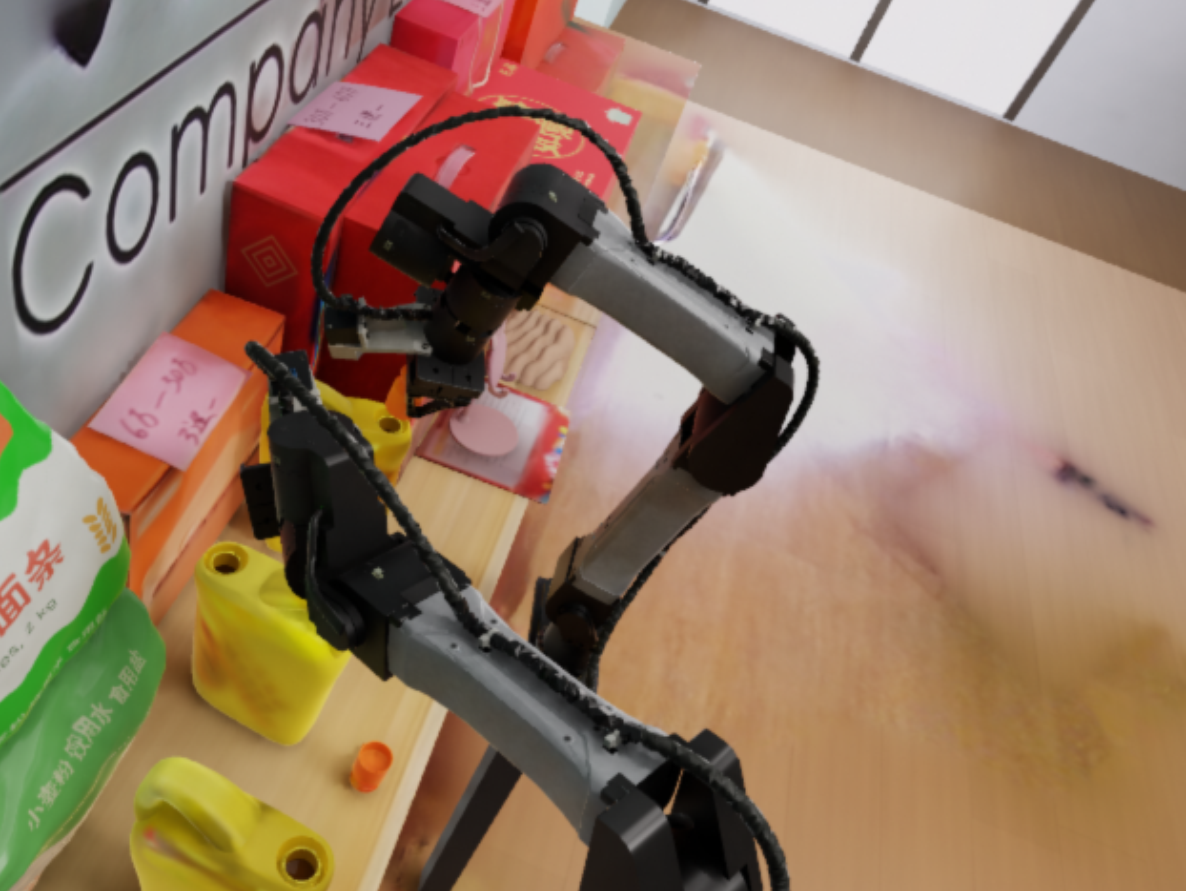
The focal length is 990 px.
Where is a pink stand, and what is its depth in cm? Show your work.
Location: (475, 437)
Edge pixels: (451, 414), (514, 446)
Apparent size = √((514 − 451)² + (446 − 414)²) = 71 px
True size ≈ 9.5 cm
Distance = focal length × true size / apparent size = 990 × 9.5 / 71 = 132.5 cm
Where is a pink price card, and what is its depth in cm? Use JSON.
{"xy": [342, 100], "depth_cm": 110.4}
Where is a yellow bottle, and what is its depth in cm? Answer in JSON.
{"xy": [250, 870], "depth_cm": 69.8}
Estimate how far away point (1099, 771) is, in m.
2.154
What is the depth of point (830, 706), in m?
2.097
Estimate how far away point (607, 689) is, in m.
1.991
